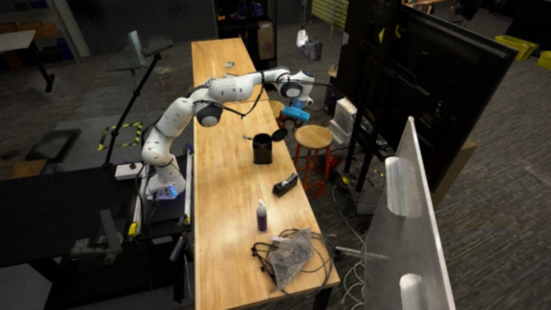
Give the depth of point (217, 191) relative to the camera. About 1.50 m.
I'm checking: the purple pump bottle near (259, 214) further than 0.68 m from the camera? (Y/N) Y.
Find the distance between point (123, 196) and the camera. About 1.53 m.
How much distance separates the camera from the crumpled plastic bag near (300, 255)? About 1.15 m.
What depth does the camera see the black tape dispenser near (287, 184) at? About 1.48 m.
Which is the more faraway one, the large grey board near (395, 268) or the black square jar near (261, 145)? The black square jar.
